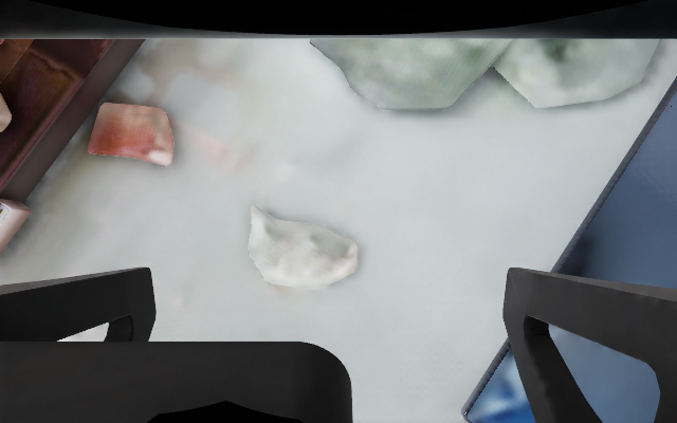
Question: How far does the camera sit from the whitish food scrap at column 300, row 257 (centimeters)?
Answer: 26.2

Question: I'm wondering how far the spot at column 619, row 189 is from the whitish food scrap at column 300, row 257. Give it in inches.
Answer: 6.5

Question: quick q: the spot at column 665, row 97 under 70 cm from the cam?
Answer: Yep

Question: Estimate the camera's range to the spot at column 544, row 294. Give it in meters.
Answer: 0.111

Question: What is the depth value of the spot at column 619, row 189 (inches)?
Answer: 10.8

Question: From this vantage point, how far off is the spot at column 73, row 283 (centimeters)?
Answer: 9.7

